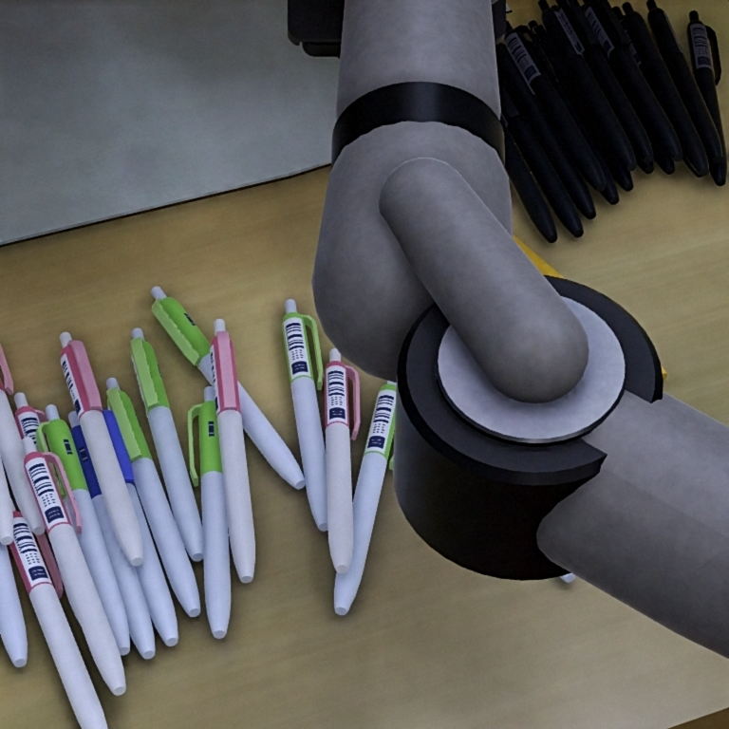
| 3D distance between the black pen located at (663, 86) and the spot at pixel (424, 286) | 45.2 cm |
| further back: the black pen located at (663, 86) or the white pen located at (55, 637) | the black pen |
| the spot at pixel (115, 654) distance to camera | 98.0 cm |
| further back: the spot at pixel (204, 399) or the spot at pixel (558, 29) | the spot at pixel (558, 29) |
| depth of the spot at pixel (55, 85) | 128.2 cm |
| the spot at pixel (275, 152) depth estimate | 124.3 cm |
